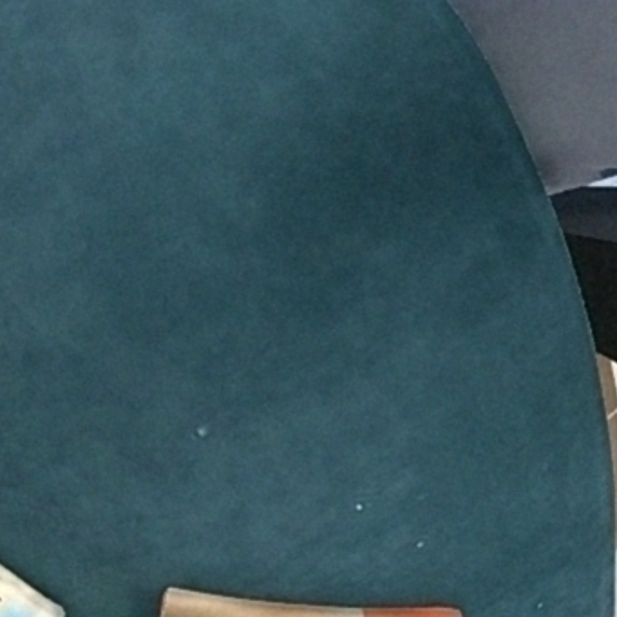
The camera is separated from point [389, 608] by 0.276 meters.
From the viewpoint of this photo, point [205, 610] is 0.249 meters away.
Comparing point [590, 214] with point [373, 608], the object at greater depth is point [590, 214].
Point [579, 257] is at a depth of 0.390 meters.
